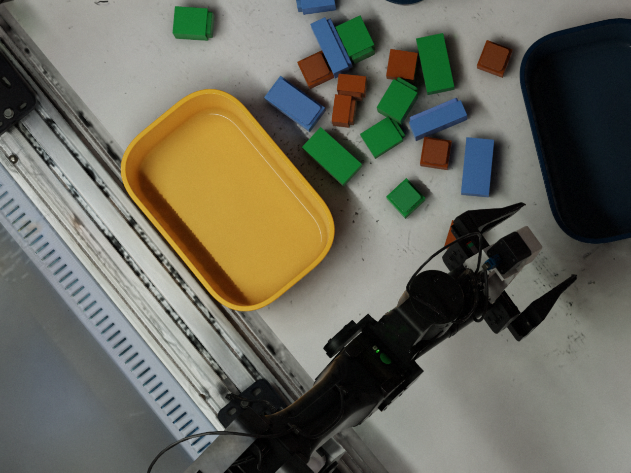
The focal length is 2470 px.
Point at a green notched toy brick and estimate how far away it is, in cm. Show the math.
Position in the image: (191, 22)
Edges: (173, 22), (213, 25)
Apparent span = √((213 - 173)² + (25 - 22)²) = 40 px
True span ≈ 4.8 cm
Distance = focal length · true span / apparent span = 2470 · 4.8 / 40 = 296.4 cm
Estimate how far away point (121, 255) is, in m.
2.839
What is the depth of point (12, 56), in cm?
286.9
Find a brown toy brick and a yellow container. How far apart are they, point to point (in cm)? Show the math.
Brown toy brick: pixel (402, 66), depth ≈ 281.4 cm
Yellow container: pixel (208, 150), depth ≈ 283.8 cm
Offset in the image plane ≈ 24.1 cm
Depth offset = 283.8 - 281.4 = 2.4 cm
Straight-line distance = √(offset in the image plane² + depth offset²) = √(24.1² + 2.4²) = 24.2 cm
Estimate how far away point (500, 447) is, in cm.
277.8
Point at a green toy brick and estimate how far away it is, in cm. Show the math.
Position in the image: (354, 46)
Edges: (347, 21), (365, 59)
Apparent span = √((365 - 347)² + (59 - 21)²) = 42 px
True span ≈ 5.0 cm
Distance = focal length · true span / apparent span = 2470 · 5.0 / 42 = 294.0 cm
